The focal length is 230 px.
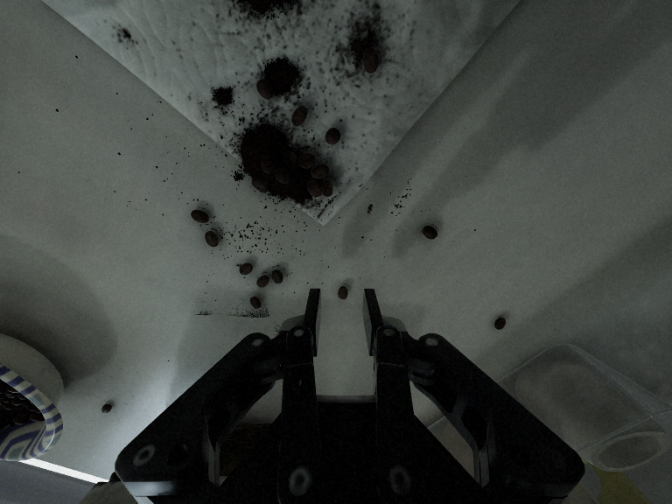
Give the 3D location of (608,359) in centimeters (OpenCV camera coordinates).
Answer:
(24.3, 9.6, 20.9)

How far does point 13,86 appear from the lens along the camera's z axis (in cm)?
12.6

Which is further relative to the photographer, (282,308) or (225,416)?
(282,308)

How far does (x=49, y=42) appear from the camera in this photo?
0.389 feet

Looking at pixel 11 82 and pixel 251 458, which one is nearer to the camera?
pixel 251 458

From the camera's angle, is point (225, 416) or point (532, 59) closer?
point (225, 416)

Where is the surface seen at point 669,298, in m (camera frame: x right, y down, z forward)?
(0.260, 0.037, 0.183)

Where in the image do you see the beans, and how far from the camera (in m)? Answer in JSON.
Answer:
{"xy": [17, 402], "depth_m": 0.213}

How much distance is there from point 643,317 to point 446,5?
10.69 inches

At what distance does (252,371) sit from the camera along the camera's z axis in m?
0.112

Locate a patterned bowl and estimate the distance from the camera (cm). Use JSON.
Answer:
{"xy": [25, 374], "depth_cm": 17.9}

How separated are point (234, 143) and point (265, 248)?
6.8cm

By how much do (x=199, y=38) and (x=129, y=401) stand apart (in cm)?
30.8

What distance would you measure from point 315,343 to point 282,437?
0.186 ft

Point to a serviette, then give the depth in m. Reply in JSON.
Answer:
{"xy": [410, 74], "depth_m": 0.123}

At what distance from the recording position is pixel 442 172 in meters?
0.144

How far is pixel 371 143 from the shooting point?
0.446ft

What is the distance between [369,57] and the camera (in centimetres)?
11.5

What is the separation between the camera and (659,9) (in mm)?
114

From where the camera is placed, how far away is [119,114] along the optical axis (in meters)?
0.131
